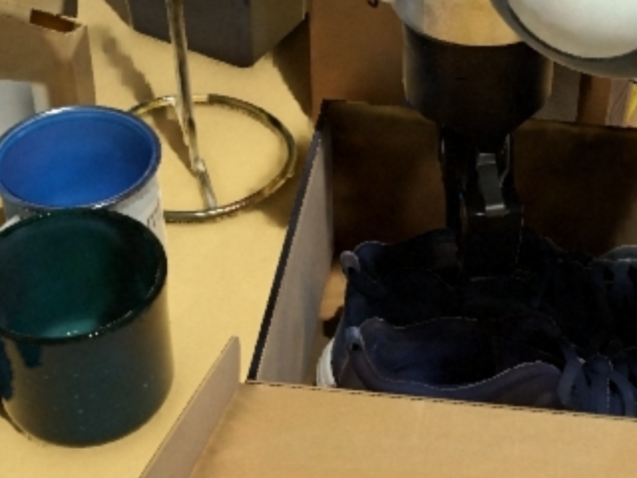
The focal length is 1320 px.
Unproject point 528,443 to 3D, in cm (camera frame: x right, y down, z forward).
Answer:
(9.1, 8.9, 56.5)

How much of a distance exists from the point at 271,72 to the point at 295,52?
1.22 inches

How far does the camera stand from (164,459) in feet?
1.587

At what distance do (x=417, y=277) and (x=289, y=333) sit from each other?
8.1 cm

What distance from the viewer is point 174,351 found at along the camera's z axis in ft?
2.619

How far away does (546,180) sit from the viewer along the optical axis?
0.783m

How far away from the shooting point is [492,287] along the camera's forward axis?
710 mm

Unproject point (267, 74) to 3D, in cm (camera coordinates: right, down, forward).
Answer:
(-3.7, -12.3, 100.0)

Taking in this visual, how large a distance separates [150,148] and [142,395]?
0.516 ft

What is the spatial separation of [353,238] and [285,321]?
16.8cm

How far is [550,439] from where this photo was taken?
1.869 ft

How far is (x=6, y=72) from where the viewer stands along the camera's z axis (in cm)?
88.0

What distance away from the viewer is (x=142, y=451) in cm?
74.5

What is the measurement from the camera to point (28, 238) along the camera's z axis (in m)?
0.752
